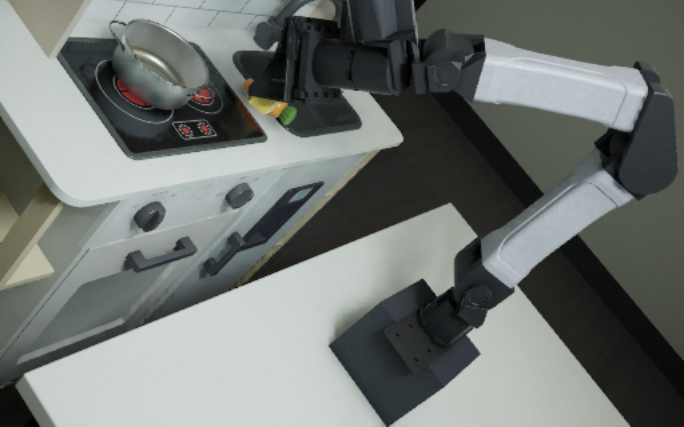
1. Is it more than 170 centimetres from the camera to the silver pot at column 151, row 50? Reply YES or NO.
NO.
2. Report the depth value at the oven knob at column 245, row 190. No need to be exact. Say it as you would aloud.
One hundred seven centimetres.
3. Quick one: depth of point column 353, row 275? No need to be exact. Say it as you would aloud.
One hundred twenty-five centimetres.
4. Point column 249, row 312 and point column 531, row 104: which of them is farther from the lens?
Point column 249, row 312.
5. How far does point column 434, row 360 lie from the point of view of this shot? No need to be exact. Say it as you would aloud.
One hundred three centimetres.
